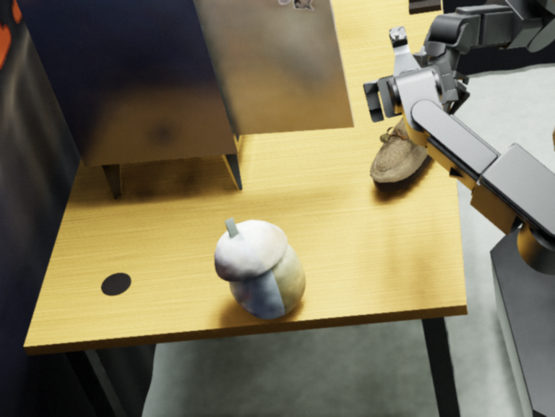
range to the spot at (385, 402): 2.74m
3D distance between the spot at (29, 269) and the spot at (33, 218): 0.11m
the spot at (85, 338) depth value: 2.04m
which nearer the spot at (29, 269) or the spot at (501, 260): The spot at (29, 269)
